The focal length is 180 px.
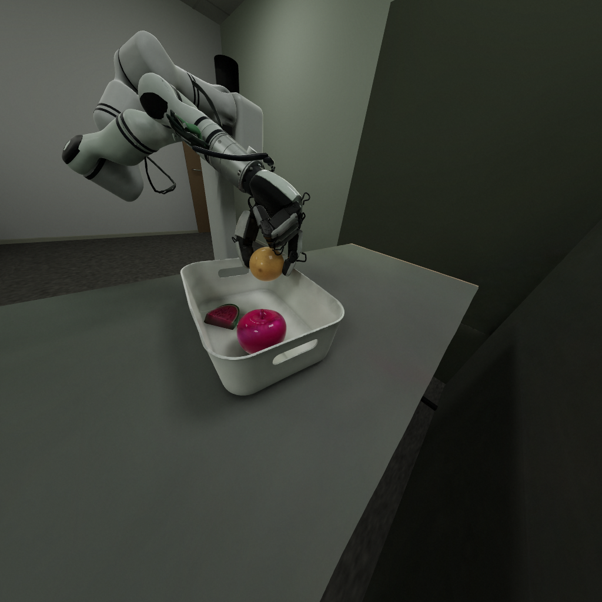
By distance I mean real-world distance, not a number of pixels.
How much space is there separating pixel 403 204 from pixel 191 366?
4.403 feet

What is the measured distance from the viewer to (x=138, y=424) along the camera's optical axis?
212 mm

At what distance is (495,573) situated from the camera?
0.273 m

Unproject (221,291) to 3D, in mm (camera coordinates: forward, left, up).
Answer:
(429, 187, 23)

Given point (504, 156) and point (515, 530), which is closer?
point (515, 530)

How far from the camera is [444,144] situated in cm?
91.6

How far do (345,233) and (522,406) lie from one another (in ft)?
4.253

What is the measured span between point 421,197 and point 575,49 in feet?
1.839

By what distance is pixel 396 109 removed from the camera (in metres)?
1.007

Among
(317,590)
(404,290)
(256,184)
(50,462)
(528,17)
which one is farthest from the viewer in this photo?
(528,17)

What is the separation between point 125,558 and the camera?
140mm

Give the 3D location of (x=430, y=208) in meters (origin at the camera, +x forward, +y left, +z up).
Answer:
(1.032, -0.727, 0.522)

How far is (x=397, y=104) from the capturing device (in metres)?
0.997

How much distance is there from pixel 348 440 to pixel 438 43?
1.580m

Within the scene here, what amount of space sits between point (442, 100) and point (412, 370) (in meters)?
1.306

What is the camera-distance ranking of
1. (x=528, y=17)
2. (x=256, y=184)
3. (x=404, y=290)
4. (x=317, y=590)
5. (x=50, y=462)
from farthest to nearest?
(x=528, y=17) > (x=404, y=290) > (x=256, y=184) > (x=50, y=462) > (x=317, y=590)

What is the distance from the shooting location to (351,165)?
1793 mm

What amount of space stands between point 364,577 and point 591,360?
886mm

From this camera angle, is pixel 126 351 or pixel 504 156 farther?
pixel 504 156

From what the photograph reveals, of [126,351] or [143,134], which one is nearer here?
[126,351]

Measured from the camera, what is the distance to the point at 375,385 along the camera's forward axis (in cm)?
29.0

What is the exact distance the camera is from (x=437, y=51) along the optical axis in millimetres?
844

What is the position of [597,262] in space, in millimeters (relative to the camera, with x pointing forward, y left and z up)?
(515, -833, 108)
